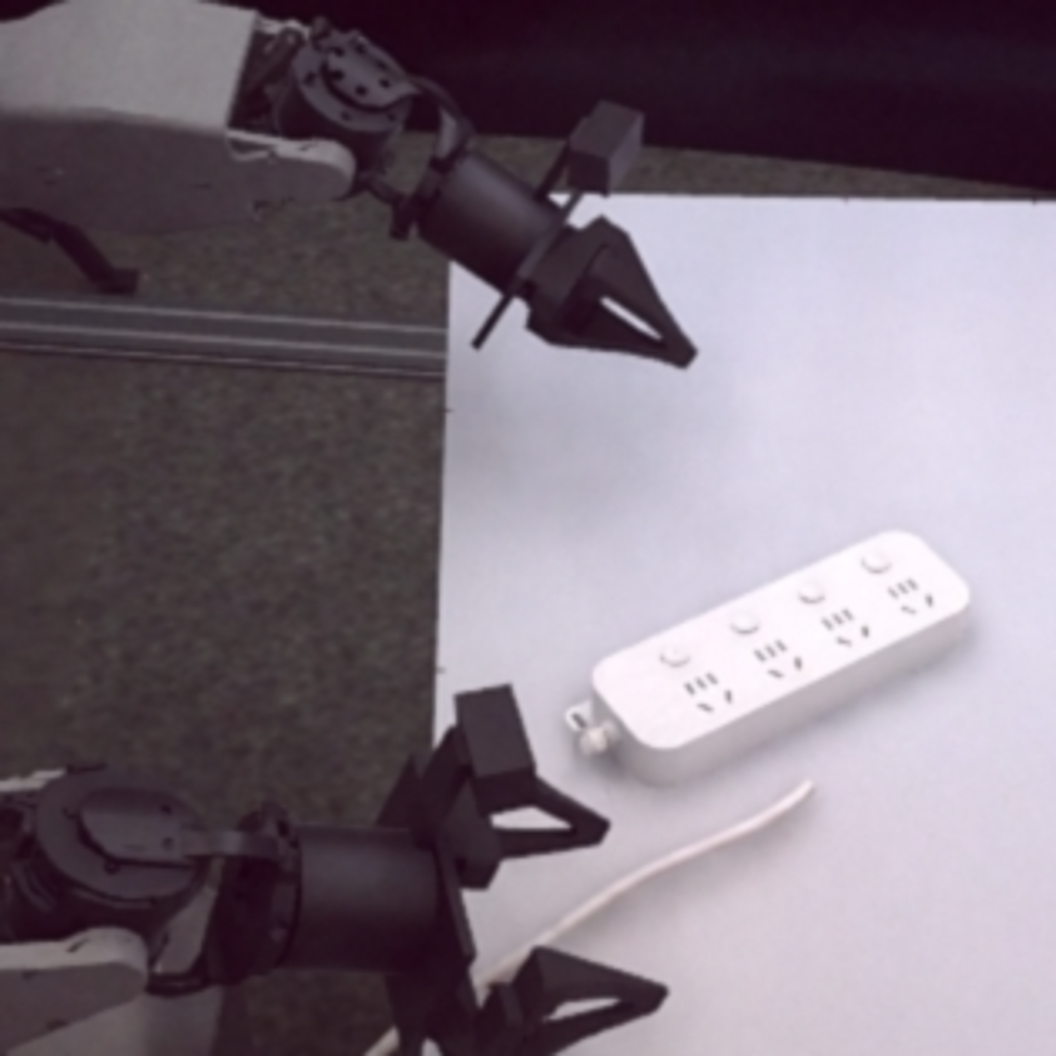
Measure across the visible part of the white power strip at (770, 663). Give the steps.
True span ≈ 7.4 cm
Edges: (738, 597), (800, 723)
Span in the image = sqrt((800 - 738)^2 + (723 - 597)^2) = 140 px
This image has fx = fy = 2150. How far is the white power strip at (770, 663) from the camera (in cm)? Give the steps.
Depth = focal length * true span / span in the image = 2150 * 7.4 / 140 = 113.6 cm
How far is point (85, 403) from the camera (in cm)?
214.1
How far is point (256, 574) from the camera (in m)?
2.001
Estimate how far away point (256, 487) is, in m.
2.082
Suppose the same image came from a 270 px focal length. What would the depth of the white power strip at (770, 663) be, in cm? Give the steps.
Depth = focal length * true span / span in the image = 270 * 7.4 / 140 = 14.3 cm
